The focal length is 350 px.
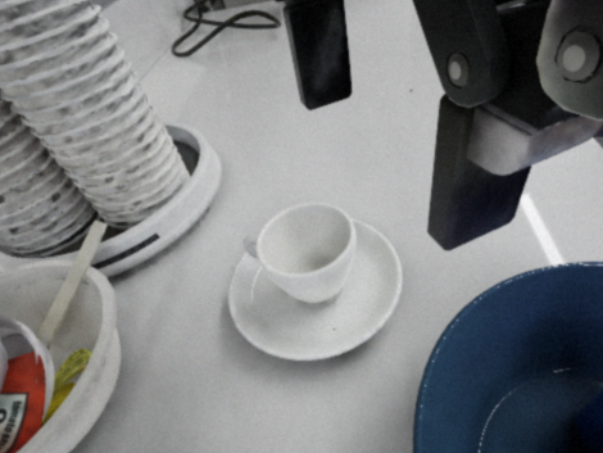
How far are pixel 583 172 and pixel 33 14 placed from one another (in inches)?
15.99

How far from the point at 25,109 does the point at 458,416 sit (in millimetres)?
324

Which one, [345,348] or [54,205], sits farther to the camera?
[54,205]

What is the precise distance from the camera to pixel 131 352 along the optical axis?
254 mm

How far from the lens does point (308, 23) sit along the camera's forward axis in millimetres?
131

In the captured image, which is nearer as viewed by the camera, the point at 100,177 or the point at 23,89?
the point at 23,89

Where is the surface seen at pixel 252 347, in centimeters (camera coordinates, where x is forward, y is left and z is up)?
(23.6, 3.2, -8.2)

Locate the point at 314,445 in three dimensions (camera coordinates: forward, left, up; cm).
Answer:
(18.5, -0.8, -11.9)

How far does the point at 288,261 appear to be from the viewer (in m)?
0.252

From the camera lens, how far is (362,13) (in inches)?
27.60

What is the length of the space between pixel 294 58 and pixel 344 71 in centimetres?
2.1

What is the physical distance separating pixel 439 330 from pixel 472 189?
0.169 m

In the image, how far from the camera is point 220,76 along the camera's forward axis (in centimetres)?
60.4

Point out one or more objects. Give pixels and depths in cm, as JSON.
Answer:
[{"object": "white cup", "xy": [314, 247], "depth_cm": 25.8}, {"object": "beige utensil", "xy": [86, 256], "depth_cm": 24.1}]

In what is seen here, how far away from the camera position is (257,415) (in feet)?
0.668

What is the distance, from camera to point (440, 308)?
227 millimetres

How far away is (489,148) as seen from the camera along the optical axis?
0.196ft
